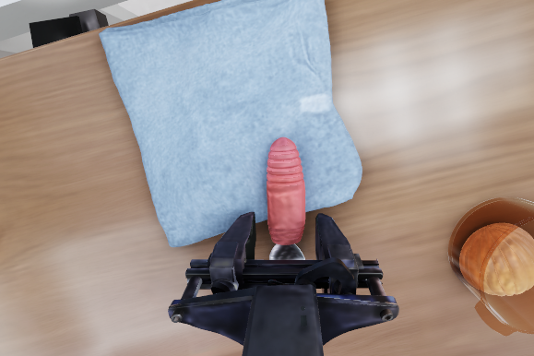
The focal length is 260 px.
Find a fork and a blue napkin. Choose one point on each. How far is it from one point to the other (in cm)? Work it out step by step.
Fork: pixel (278, 182), depth ~ 16.1 cm
Blue napkin: pixel (177, 75), depth ~ 16.7 cm
Difference across the image ~ 9.5 cm
Depth difference = 16.7 - 16.1 = 0.6 cm
Total distance = sqrt(difference across the image**2 + depth difference**2) = sqrt(9.5**2 + 0.6**2) = 9.5 cm
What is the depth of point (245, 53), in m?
0.16
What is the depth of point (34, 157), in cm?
18.8
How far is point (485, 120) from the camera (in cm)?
18.4
